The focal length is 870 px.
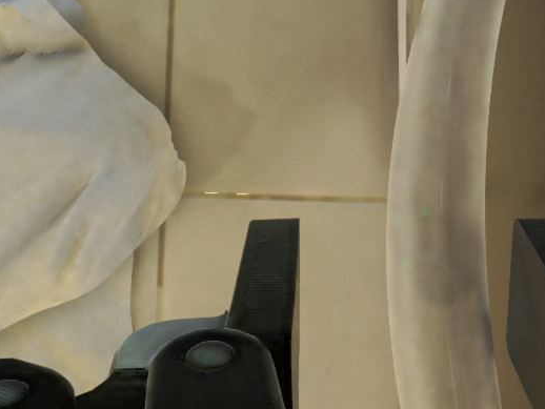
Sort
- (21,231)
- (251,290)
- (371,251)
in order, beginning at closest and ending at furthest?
(251,290)
(21,231)
(371,251)

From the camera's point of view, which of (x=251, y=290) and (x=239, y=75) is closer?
(x=251, y=290)

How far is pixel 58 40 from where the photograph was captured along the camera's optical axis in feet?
1.052

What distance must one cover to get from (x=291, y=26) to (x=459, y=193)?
236 mm

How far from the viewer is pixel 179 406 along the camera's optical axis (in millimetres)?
72

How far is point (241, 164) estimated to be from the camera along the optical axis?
34.1 cm

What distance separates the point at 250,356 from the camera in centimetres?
8.0

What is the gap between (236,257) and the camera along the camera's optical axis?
334 millimetres

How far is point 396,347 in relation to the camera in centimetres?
14.1

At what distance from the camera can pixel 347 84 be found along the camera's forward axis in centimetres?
34.8

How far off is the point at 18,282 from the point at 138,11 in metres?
0.120

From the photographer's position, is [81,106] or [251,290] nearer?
[251,290]

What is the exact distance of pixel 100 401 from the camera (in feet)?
0.276

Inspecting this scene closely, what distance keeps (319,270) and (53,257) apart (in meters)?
0.099

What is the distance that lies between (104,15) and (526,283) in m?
0.270

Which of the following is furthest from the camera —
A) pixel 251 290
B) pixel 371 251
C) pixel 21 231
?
pixel 371 251

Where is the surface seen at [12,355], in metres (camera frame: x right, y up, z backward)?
(-0.095, -0.056, -0.321)

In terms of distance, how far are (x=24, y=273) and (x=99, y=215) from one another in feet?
0.105

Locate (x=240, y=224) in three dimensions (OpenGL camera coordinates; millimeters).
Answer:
(-12, -8, -336)

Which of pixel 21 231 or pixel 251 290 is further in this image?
pixel 21 231

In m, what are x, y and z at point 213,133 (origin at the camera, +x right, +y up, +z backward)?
(-0.023, 0.028, -0.342)

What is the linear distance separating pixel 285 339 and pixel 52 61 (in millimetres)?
257

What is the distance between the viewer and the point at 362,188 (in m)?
0.340
